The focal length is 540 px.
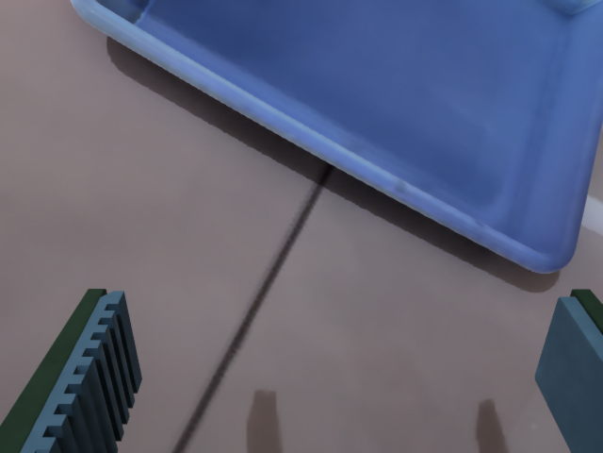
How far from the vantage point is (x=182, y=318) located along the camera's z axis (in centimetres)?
22.9

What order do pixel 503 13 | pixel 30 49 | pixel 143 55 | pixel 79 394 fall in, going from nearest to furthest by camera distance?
pixel 79 394 → pixel 143 55 → pixel 30 49 → pixel 503 13

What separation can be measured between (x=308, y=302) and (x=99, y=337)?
0.157 meters

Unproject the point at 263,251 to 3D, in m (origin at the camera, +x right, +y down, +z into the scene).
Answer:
(-0.018, 0.012, 0.249)

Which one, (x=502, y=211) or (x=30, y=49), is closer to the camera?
(x=30, y=49)

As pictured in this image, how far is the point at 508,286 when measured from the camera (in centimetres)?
28.1

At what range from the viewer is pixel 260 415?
22.5 cm

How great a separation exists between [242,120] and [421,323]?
0.132 m

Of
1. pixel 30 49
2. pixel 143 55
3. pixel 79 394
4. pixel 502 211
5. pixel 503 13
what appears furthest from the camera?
pixel 503 13

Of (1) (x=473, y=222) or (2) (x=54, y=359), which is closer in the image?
(2) (x=54, y=359)

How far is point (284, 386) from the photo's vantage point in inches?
9.12

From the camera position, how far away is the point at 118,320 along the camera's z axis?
0.104 m

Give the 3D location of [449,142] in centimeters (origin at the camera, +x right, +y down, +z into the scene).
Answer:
(8.2, -4.6, 29.8)

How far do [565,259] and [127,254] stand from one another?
20.1 cm

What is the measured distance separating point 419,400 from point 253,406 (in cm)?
7.7

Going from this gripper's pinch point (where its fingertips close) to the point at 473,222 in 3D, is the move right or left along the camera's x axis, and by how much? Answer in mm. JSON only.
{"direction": "right", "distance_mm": 71}

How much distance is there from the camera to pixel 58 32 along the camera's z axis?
0.841 feet

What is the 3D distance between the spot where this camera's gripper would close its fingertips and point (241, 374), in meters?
0.127

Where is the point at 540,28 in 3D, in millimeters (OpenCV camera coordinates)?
(155, -128, 350)

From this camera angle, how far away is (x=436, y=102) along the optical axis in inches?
12.00

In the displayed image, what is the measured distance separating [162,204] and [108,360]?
0.150 m

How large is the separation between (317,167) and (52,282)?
132 millimetres

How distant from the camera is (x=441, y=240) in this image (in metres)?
0.278

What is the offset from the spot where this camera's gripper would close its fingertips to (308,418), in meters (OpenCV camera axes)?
(-0.004, 0.059, 0.118)

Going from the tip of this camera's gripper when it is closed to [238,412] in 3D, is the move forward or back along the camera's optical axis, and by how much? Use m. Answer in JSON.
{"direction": "forward", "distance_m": 0.111}

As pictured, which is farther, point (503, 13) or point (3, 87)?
point (503, 13)

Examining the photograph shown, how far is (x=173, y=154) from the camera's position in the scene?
0.252m
